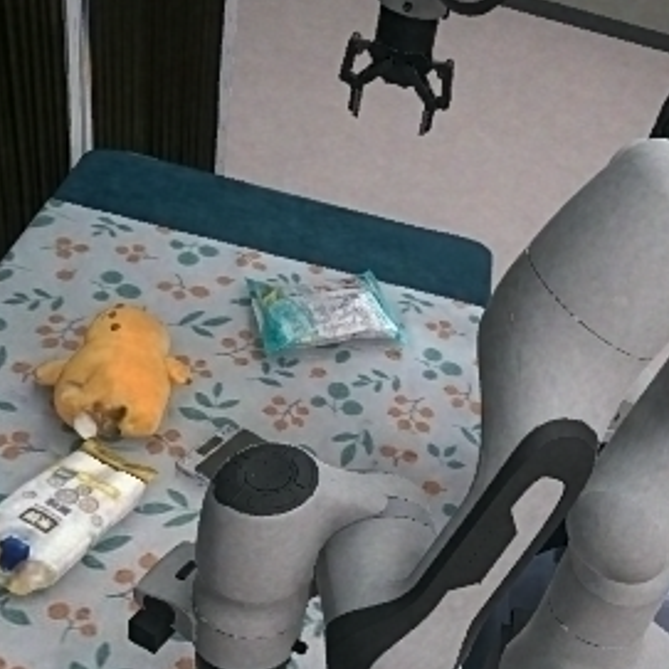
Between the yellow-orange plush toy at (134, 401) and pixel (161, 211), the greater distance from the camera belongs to pixel (161, 211).
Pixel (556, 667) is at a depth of 99cm.
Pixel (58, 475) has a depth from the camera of 119cm.
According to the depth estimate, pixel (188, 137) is 242cm from the camera.
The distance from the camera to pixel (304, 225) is 176cm.
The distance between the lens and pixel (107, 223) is 167cm.
